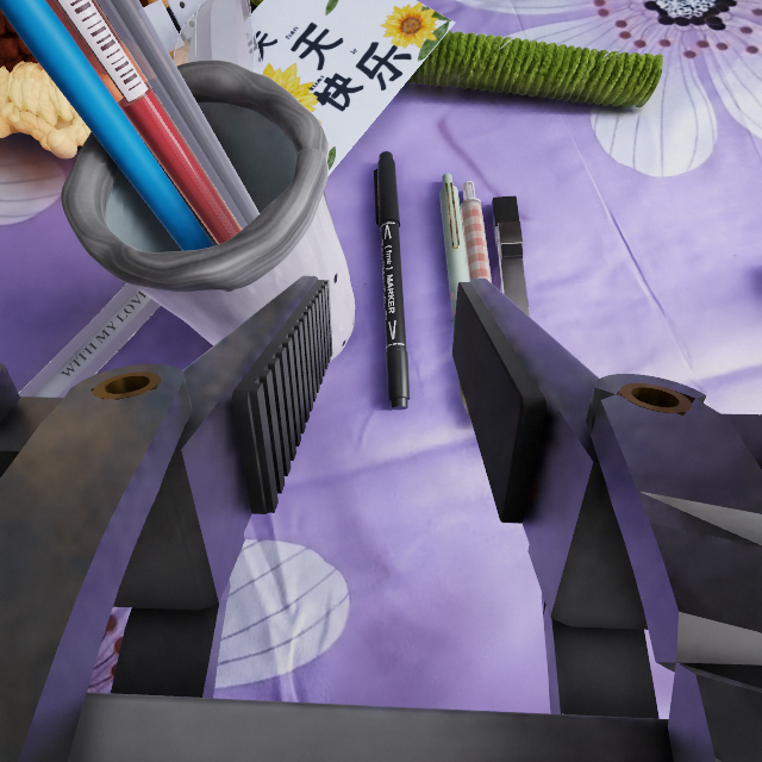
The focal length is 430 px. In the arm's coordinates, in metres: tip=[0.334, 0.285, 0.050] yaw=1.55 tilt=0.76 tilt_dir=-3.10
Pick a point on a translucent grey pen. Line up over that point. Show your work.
Translucent grey pen: at (185, 110)
Spot straight below the gripper: (402, 395)
Offset right in the picture ≈ -0.060 m
Offset up in the picture ≈ 0.060 m
Picture right, in the arm's axes = (cos(yaw), sin(yaw)) = (cos(1.55), sin(1.55)) = (0.021, 1.000)
Picture up, in the arm's axes = (-sin(yaw), cos(yaw)) = (-1.000, 0.021)
Move = offset right · picture right + offset up · picture up = -0.060 · (0.021, 1.000) + 0.060 · (-1.000, 0.021) = (-0.061, -0.059) m
New position = tip + move = (0.334, 0.285) + (-0.061, -0.059) = (0.273, 0.226) m
Distance to move = √((-0.061)² + (-0.059)²) = 0.085 m
Lined up before the move (within 0.02 m)? 0.085 ≥ 0.02, so no
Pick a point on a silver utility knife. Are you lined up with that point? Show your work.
Silver utility knife: at (506, 244)
Spot straight below the gripper: (402, 395)
Offset right in the picture ≈ 0.049 m
Offset up in the picture ≈ 0.077 m
Picture right, in the arm's axes = (cos(yaw), sin(yaw)) = (cos(1.55), sin(1.55)) = (0.021, 1.000)
Picture up, in the arm's axes = (-sin(yaw), cos(yaw)) = (-1.000, 0.021)
Move = offset right · picture right + offset up · picture up = 0.049 · (0.021, 1.000) + 0.077 · (-1.000, 0.021) = (-0.076, 0.051) m
New position = tip + move = (0.334, 0.285) + (-0.076, 0.051) = (0.258, 0.336) m
Distance to move = √((-0.076)² + 0.051²) = 0.092 m
Lined up (within 0.02 m)? 0.092 ≥ 0.02, so no
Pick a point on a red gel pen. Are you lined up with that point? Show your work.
Red gel pen: at (214, 210)
Spot straight below the gripper: (402, 395)
Offset right in the picture ≈ -0.061 m
Offset up in the picture ≈ 0.047 m
Picture right, in the arm's axes = (cos(yaw), sin(yaw)) = (cos(1.55), sin(1.55)) = (0.021, 1.000)
Picture up, in the arm's axes = (-sin(yaw), cos(yaw)) = (-1.000, 0.021)
Move = offset right · picture right + offset up · picture up = -0.061 · (0.021, 1.000) + 0.047 · (-1.000, 0.021) = (-0.048, -0.060) m
New position = tip + move = (0.334, 0.285) + (-0.048, -0.060) = (0.286, 0.225) m
Distance to move = √((-0.048)² + (-0.060)²) = 0.077 m
Lined up (within 0.02 m)? 0.077 ≥ 0.02, so no
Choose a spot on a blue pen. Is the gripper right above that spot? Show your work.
Blue pen: at (37, 33)
Spot straight below the gripper: (402, 395)
Offset right in the picture ≈ -0.081 m
Offset up in the picture ≈ 0.054 m
Picture right, in the arm's axes = (cos(yaw), sin(yaw)) = (cos(1.55), sin(1.55)) = (0.021, 1.000)
Picture up, in the arm's axes = (-sin(yaw), cos(yaw)) = (-1.000, 0.021)
Move = offset right · picture right + offset up · picture up = -0.081 · (0.021, 1.000) + 0.054 · (-1.000, 0.021) = (-0.056, -0.080) m
New position = tip + move = (0.334, 0.285) + (-0.056, -0.080) = (0.278, 0.205) m
Distance to move = √((-0.056)² + (-0.080)²) = 0.098 m
Lined up (within 0.02 m)? 0.098 ≥ 0.02, so no
